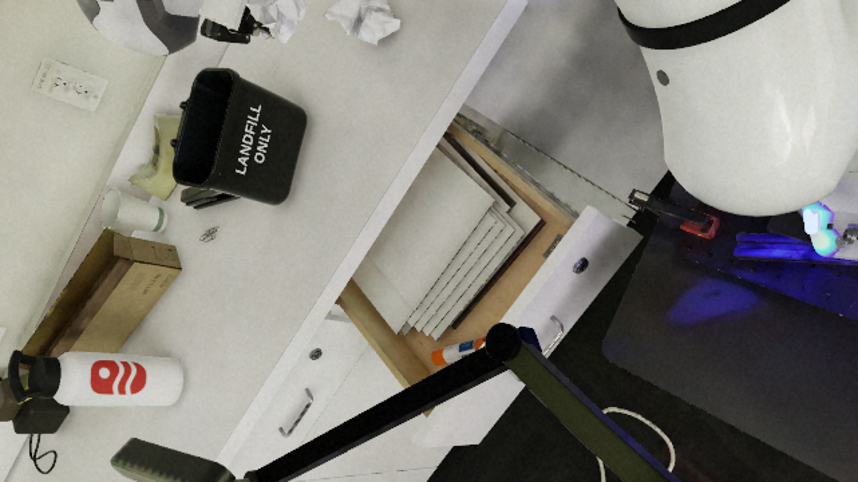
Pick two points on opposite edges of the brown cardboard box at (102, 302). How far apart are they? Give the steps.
True size ≈ 15.8 cm
Endpoints: (69, 280), (137, 326)
Size in the image = √((137 − 69)² + (326 − 280)²) = 82 px
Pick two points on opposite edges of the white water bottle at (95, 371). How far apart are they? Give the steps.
True size ≈ 9.2 cm
Endpoints: (94, 405), (96, 352)
Size in the image = √((96 − 94)² + (405 − 352)²) = 53 px
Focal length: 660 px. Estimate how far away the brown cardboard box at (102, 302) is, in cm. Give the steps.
Depth = focal length × true size / size in the image = 660 × 15.8 / 82 = 127.2 cm
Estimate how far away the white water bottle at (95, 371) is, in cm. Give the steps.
Depth = focal length × true size / size in the image = 660 × 9.2 / 53 = 114.6 cm
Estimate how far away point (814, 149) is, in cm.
34.0
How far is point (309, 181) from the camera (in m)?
1.121
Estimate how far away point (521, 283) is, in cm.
101.9
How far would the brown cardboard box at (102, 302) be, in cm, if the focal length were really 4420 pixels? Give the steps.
Depth = focal length × true size / size in the image = 4420 × 15.8 / 82 = 851.7 cm
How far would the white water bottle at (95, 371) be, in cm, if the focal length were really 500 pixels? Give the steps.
Depth = focal length × true size / size in the image = 500 × 9.2 / 53 = 86.8 cm
